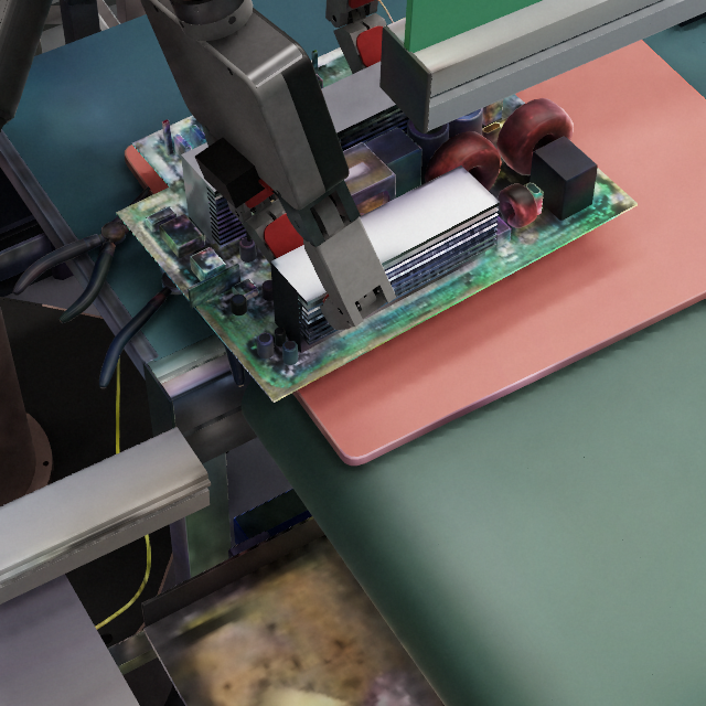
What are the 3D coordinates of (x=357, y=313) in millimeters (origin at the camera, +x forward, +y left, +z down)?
(1112, -3, -26)

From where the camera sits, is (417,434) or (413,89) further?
(417,434)

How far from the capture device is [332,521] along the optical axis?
4.062 feet

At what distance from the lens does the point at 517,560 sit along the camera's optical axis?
118.3 cm

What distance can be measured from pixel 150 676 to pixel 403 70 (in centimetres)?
110.2

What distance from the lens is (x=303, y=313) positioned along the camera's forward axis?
3.867 ft

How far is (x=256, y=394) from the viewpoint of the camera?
4.260ft

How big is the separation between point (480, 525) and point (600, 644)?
4.90 inches

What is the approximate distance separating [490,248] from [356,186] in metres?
0.112

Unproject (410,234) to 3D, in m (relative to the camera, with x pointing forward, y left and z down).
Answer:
(1.201, -0.042, -0.086)

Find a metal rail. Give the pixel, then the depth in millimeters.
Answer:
[59, 531], 1166 millimeters

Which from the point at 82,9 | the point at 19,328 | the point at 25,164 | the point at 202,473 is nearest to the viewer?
the point at 202,473

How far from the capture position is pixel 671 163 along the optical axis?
1415 millimetres

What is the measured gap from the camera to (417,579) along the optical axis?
1.181 m

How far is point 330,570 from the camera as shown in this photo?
1.448 meters

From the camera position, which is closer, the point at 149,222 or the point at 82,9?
the point at 149,222

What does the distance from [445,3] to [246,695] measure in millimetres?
775

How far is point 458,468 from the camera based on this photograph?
1233 mm
